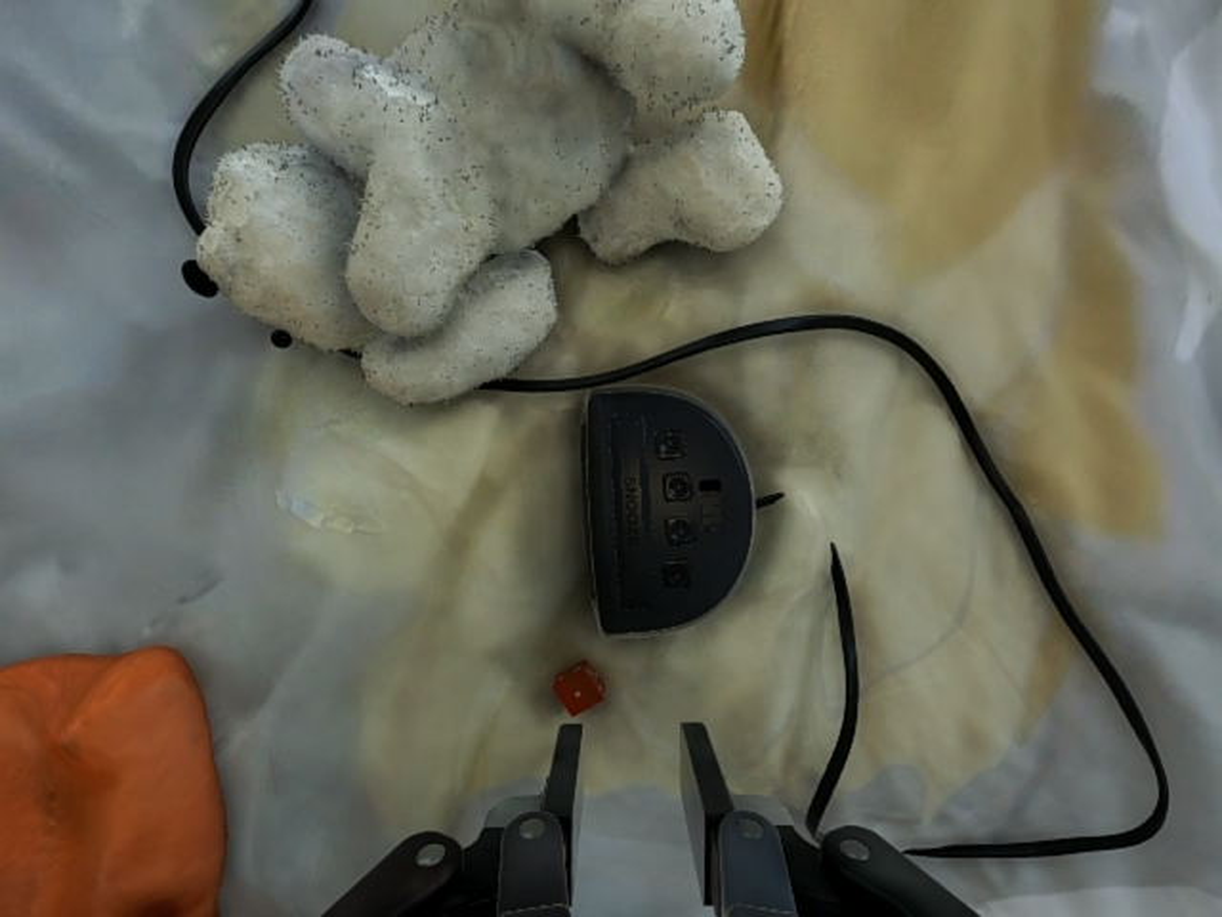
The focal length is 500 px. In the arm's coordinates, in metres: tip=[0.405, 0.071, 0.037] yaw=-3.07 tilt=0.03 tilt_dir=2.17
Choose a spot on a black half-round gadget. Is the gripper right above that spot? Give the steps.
Black half-round gadget: at (638, 556)
Going straight down, the gripper lands at: (622, 650)
Offset right in the image: about 0.005 m
Offset up in the image: about 0.049 m
Image right, in the arm's axes = (cos(yaw), sin(yaw)) = (cos(-3.07), sin(-3.07)) = (-0.997, -0.072)
Image up, in the arm's axes = (-sin(yaw), cos(yaw)) = (0.072, -0.997)
Move = offset right * image right + offset up * image up = 0.005 * (-0.997, -0.072) + 0.049 * (0.072, -0.997) = (-0.001, -0.049) m
Goal = tip + move = (0.405, 0.071) + (-0.001, -0.049) = (0.404, 0.022) m
Length of the move = sqrt((-0.001)^2 + (-0.049)^2) = 0.049 m
Lined up (within 0.02 m)? 0.049 >= 0.02, so no
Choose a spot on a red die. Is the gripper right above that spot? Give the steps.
Red die: at (577, 696)
Going straight down, the gripper lands at: (622, 650)
Offset right in the image: about -0.019 m
Offset up in the image: about -0.016 m
Image right, in the arm's axes = (cos(yaw), sin(yaw)) = (cos(-3.07), sin(-3.07)) = (-0.997, -0.072)
Image up, in the arm's axes = (-sin(yaw), cos(yaw)) = (0.072, -0.997)
Move = offset right * image right + offset up * image up = -0.019 * (-0.997, -0.072) + (-0.016) * (0.072, -0.997) = (0.018, 0.017) m
Goal = tip + move = (0.405, 0.071) + (0.018, 0.017) = (0.423, 0.088) m
Length of the move = sqrt(0.018^2 + 0.017^2) = 0.025 m
Lined up (within 0.02 m)? 0.025 >= 0.02, so no
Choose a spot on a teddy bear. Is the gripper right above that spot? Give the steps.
Teddy bear: at (321, 262)
Going straight down, the gripper lands at: (622, 650)
Offset right in the image: about -0.096 m
Offset up in the image: about 0.145 m
Image right, in the arm's axes = (cos(yaw), sin(yaw)) = (cos(-3.07), sin(-3.07)) = (-0.997, -0.072)
Image up, in the arm's axes = (-sin(yaw), cos(yaw)) = (0.072, -0.997)
Move = offset right * image right + offset up * image up = -0.096 * (-0.997, -0.072) + 0.145 * (0.072, -0.997) = (0.106, -0.138) m
Goal = tip + move = (0.405, 0.071) + (0.106, -0.138) = (0.511, -0.067) m
Length of the move = sqrt(0.106^2 + (-0.138)^2) = 0.174 m
Lined up (within 0.02 m)? 0.174 >= 0.02, so no
